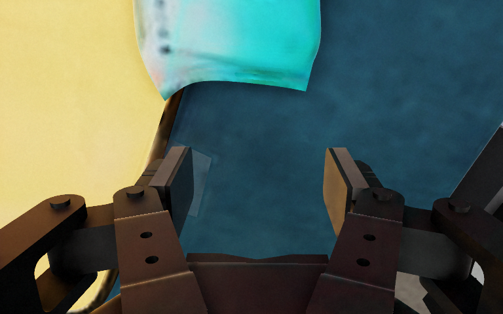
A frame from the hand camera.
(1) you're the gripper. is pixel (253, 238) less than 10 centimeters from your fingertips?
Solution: No
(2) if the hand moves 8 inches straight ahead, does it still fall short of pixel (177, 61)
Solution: No
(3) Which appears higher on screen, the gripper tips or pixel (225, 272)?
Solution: The gripper tips
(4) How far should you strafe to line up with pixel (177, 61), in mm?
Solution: left: 45
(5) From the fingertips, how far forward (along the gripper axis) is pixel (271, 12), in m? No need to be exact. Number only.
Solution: 0.08
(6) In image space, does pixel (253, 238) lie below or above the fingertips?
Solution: Below
